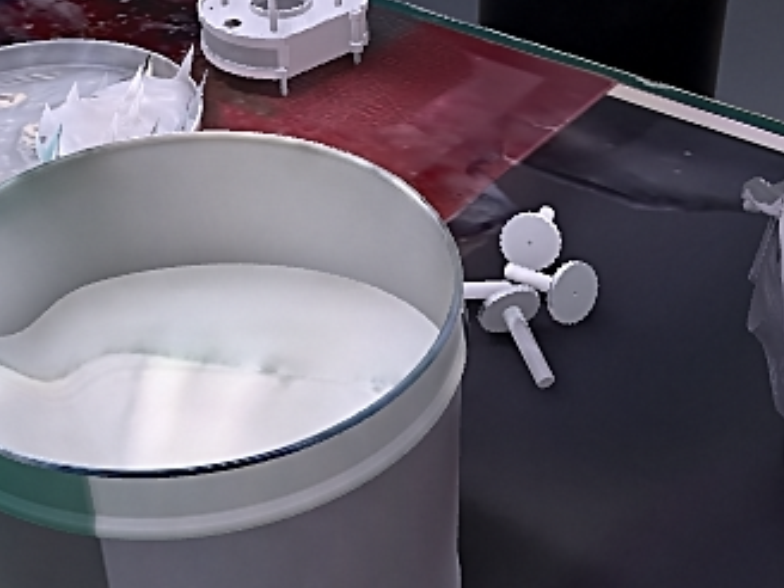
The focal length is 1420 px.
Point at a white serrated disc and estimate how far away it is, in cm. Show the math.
Position in the image: (519, 242)
Edges: (502, 248), (559, 234)
Apparent size = √((559 − 502)² + (248 − 234)²) = 59 px
True size ≈ 2.0 cm
Distance = focal length × true size / apparent size = 1420 × 2.0 / 59 = 48.1 cm
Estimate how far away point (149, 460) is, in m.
0.339
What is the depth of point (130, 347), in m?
0.368
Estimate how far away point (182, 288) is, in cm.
38.7
